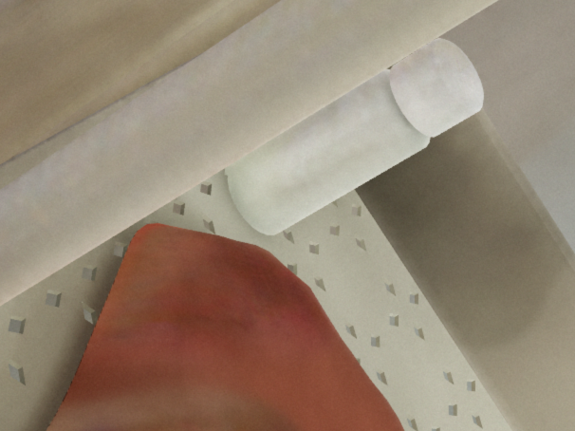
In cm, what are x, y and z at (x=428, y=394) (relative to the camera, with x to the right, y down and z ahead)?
(3.6, 4.6, 40.2)

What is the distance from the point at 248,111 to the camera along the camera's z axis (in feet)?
0.61

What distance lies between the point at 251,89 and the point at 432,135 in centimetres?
17.3

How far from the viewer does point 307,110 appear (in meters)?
0.19

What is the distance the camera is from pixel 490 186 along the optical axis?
0.41 metres

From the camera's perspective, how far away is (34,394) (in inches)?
11.50

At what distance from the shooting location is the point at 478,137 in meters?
0.40

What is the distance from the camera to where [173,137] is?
0.630 feet

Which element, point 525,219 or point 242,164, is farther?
point 525,219

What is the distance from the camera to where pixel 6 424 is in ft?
0.93

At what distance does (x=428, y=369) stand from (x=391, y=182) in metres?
0.05

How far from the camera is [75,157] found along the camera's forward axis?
200 mm

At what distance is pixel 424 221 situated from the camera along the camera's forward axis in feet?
1.36

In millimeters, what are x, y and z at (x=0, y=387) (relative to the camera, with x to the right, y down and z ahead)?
(-53, 32, 286)

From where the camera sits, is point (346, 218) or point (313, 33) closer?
point (313, 33)

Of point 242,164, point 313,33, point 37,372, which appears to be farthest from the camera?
point 242,164

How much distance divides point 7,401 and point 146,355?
2.7 centimetres

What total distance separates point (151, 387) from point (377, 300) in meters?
0.13

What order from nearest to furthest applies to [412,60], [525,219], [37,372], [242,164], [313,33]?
[313,33], [37,372], [412,60], [242,164], [525,219]

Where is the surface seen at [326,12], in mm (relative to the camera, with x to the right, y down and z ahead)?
(4, -23, 178)

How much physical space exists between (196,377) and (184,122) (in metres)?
0.11

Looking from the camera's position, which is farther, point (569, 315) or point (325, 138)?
point (569, 315)
